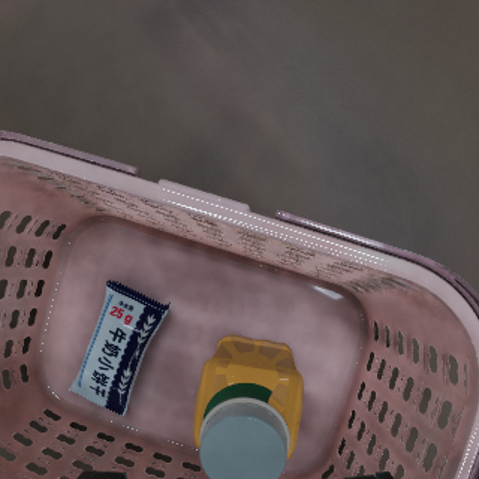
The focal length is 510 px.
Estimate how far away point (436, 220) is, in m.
0.374
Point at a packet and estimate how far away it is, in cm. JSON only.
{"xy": [111, 367], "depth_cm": 33.0}
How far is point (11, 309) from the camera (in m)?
0.298
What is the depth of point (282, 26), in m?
0.376
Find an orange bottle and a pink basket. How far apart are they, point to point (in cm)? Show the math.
Orange bottle: at (261, 368), depth ≈ 25.7 cm
Pink basket: at (315, 297), depth ≈ 36.2 cm
Gap in the image plane ≈ 4.1 cm
Depth gap = 36.2 - 25.7 = 10.5 cm
Distance = √(gap in the image plane² + depth gap²) = √(4.1² + 10.5²) = 11.3 cm
